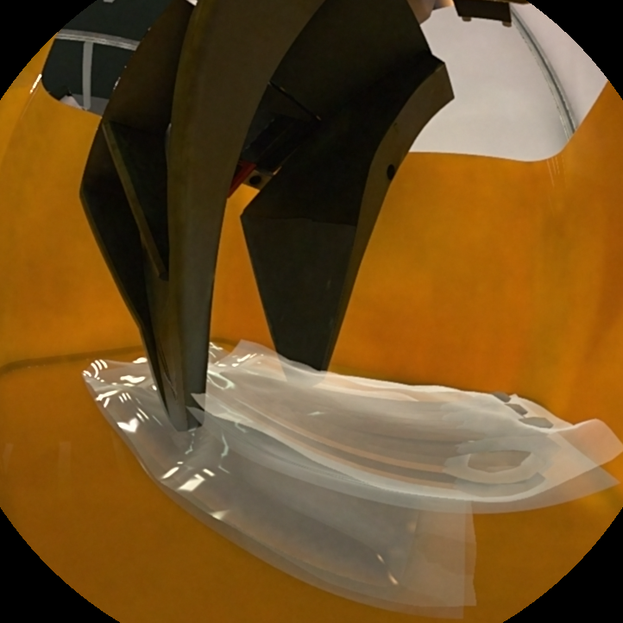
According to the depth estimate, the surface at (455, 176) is one hundred four millimetres from the camera.
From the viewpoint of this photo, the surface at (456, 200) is one hundred five millimetres away.
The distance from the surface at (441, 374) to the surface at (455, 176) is one hundred millimetres.
